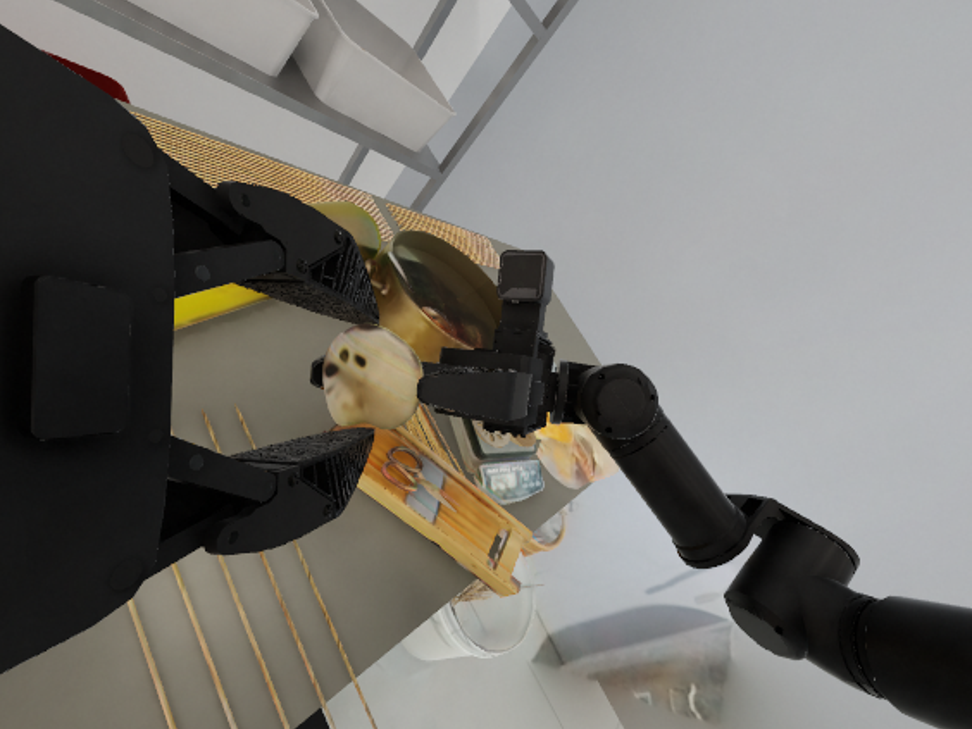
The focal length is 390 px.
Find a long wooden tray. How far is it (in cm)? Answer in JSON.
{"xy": [485, 516], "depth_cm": 55.3}
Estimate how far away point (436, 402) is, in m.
0.179
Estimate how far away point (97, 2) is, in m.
0.642
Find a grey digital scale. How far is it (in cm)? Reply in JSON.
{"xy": [523, 474], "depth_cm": 67.6}
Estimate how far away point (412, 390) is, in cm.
17.7
